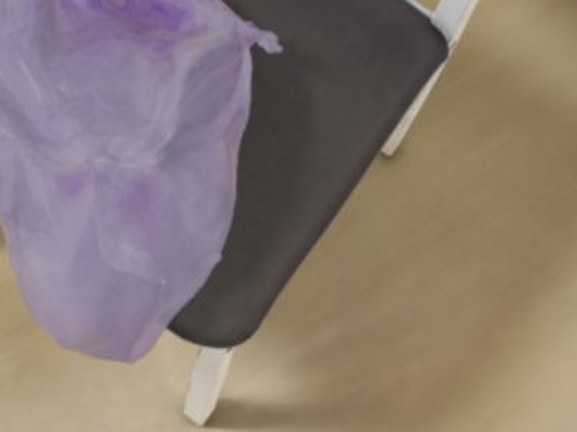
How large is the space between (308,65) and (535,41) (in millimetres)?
569

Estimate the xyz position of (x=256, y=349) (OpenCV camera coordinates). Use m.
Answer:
(-0.035, 0.143, 2.457)

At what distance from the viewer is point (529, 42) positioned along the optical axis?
2.579 m

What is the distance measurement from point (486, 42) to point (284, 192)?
0.603m

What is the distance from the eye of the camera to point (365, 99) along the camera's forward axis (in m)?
2.075

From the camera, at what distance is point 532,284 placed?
2.501 m

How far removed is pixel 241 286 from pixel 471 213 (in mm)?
559

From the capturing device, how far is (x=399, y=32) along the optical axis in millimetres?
2100

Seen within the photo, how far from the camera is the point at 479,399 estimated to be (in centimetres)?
246.1

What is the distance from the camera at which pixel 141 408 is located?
2429 mm

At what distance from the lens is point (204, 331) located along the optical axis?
2.008m

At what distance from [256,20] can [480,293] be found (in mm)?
541

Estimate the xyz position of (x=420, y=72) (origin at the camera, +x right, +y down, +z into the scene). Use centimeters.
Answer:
(12.1, -13.2, 209.4)

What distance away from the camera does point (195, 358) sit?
244.9 cm

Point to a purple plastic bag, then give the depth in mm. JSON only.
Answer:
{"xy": [127, 124], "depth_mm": 1964}
